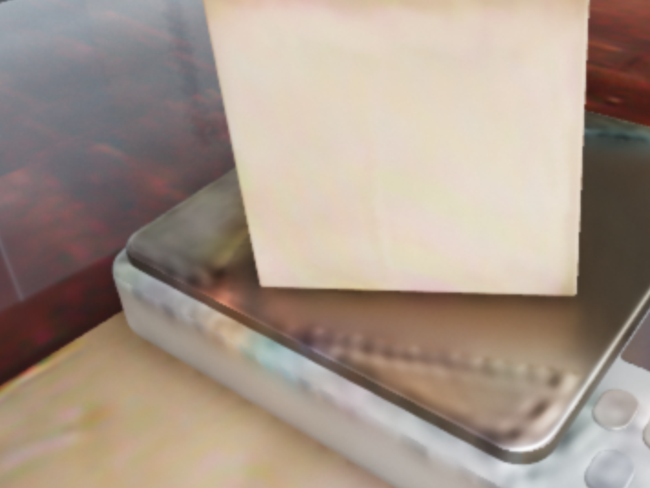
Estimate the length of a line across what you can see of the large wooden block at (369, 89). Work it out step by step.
True size ≈ 5.9 cm
Edge pixels: (221, 89), (583, 89)
Size in the image = 583 − 221 = 362 px
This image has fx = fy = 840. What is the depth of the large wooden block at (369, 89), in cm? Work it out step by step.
Distance from the camera = focal length × true size / size in the image = 840 × 5.9 / 362 = 13.7 cm
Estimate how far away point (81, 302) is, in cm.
20.1
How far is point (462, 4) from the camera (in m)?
0.13
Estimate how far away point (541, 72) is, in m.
0.13
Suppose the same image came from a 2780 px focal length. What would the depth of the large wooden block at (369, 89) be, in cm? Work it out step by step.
Distance from the camera = focal length × true size / size in the image = 2780 × 5.9 / 362 = 45.3 cm
